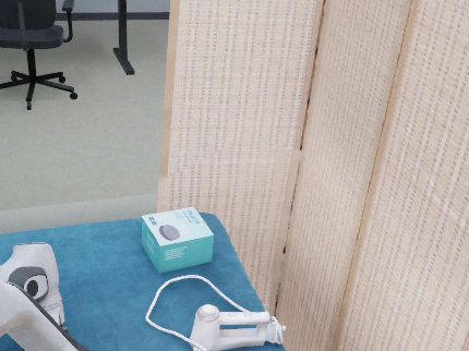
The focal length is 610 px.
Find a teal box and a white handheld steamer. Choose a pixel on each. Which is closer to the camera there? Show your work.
Teal box: pixel (191, 247), depth ≈ 172.9 cm
White handheld steamer: pixel (208, 340), depth ≈ 146.2 cm
Depths: 146.2 < 172.9
Closer: white handheld steamer
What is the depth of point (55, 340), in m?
0.914
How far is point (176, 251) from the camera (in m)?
1.710
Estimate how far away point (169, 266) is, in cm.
172.7
